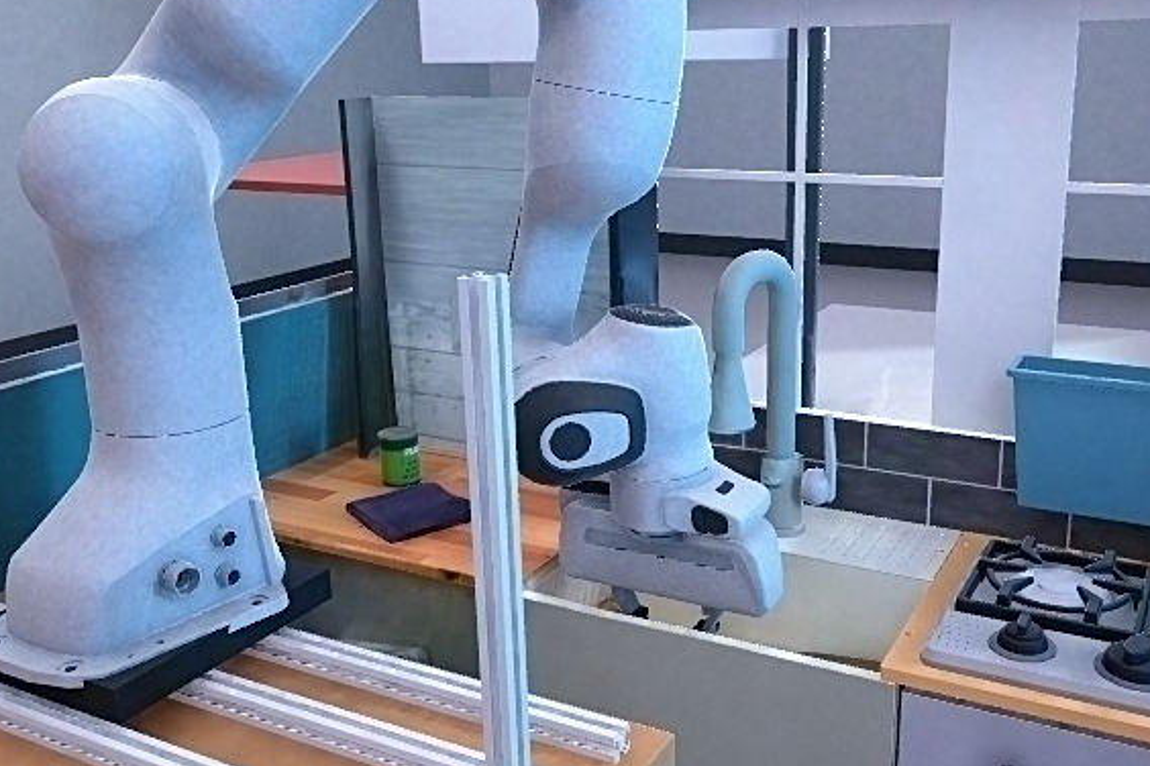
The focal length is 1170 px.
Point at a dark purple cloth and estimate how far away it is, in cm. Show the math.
Pixel: (396, 526)
Endpoints: (363, 524), (464, 499)
Size in pixels = √((464 - 363)² + (524 - 499)²) = 104 px
Physical size ≈ 10.4 cm
Distance = focal length · physical size / size in pixels = 1170 · 10.4 / 104 = 117.0 cm
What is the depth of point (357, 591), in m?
1.131
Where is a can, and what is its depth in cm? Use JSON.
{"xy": [396, 439], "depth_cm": 122.9}
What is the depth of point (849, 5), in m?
1.040
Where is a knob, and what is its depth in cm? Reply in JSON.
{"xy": [1012, 640], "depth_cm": 85.8}
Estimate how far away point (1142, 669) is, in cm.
81.3
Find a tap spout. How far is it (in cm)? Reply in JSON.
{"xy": [783, 343], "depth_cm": 106.2}
